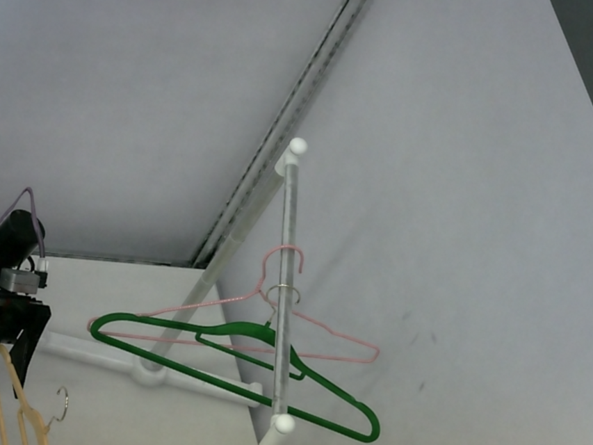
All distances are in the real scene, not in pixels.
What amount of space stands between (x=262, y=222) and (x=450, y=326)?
0.616 m

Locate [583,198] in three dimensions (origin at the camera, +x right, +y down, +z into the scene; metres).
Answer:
(0.349, -0.029, 2.832)

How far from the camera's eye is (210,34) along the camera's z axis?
3388 mm

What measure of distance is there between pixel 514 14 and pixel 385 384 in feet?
1.842

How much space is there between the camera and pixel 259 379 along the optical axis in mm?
3590

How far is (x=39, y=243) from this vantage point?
305.6cm

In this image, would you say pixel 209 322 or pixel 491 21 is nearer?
pixel 491 21

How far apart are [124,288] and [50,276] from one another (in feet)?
0.395

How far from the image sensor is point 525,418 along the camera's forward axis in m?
2.905

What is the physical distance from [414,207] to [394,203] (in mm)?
59

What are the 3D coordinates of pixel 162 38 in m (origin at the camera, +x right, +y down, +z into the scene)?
(-0.194, -0.266, 3.372)

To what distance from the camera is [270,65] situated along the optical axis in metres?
3.471

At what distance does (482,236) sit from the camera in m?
3.037

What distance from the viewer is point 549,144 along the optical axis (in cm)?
291.2

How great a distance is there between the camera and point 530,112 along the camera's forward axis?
2.959m

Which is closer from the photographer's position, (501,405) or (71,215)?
(501,405)

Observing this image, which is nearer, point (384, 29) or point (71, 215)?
point (384, 29)
